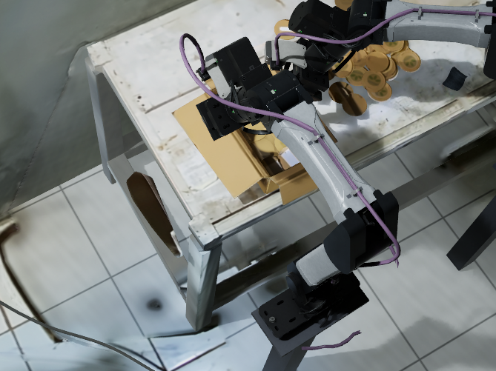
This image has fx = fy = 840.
1. How far into the scene is the golden-tan disk at column 372, row 61, counting from the camera?
roughly 1.87 m
2. I'd like to know the width of the golden-tan disk at column 372, row 61.
roughly 0.05 m
